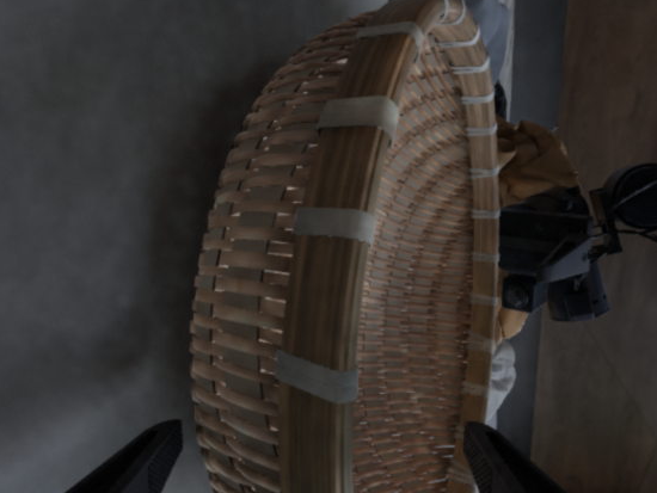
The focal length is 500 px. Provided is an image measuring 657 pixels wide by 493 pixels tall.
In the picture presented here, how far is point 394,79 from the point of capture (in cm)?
12.5

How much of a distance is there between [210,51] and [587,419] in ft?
4.669

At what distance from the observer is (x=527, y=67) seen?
3.825 feet

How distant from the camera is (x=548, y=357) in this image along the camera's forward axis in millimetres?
1265

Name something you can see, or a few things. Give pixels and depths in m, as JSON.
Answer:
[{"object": "woven basket", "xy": [330, 135], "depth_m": 0.122}]

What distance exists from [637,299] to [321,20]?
3.795ft

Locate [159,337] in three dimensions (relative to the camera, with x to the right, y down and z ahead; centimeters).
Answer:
(-5.8, 3.1, 17.3)

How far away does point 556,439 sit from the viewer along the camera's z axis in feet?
4.415

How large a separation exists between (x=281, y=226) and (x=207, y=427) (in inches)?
2.57

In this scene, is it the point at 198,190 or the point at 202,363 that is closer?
the point at 202,363

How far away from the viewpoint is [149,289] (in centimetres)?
16.8

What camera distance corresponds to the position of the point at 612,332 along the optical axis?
1.187 metres

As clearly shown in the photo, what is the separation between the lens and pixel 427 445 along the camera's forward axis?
325 mm

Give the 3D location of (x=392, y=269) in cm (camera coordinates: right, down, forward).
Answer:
(4.5, 1.6, 35.2)

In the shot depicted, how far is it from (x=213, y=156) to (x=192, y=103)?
0.87 inches

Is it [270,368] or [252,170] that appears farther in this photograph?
[252,170]

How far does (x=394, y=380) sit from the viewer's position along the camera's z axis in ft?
1.132

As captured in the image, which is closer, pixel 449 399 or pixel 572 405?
pixel 449 399
